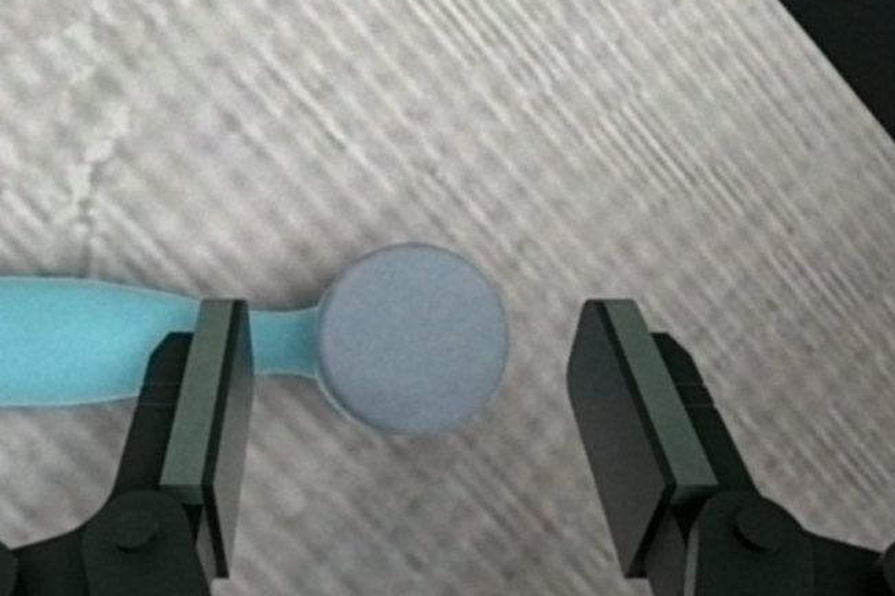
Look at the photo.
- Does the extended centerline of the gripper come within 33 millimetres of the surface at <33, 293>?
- No.
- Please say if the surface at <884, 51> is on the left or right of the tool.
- Right.
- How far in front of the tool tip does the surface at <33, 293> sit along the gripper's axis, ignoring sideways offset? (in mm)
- 23 millimetres.
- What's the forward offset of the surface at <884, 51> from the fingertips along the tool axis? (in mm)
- 246 millimetres.
